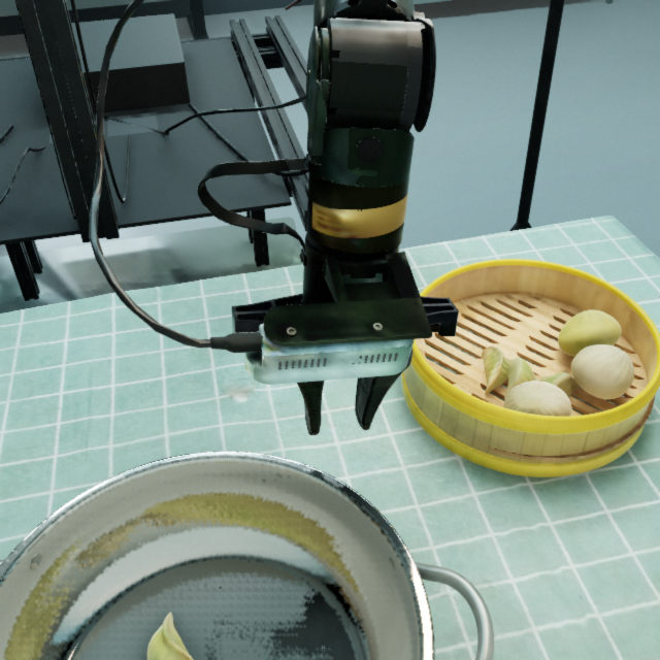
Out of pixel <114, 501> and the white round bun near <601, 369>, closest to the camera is pixel <114, 501>.
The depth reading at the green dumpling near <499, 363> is 64.6 centimeters.
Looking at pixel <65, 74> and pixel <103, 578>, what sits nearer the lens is pixel <103, 578>.
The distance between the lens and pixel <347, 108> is 38.8 centimeters.
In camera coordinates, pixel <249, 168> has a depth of 42.5 centimeters.
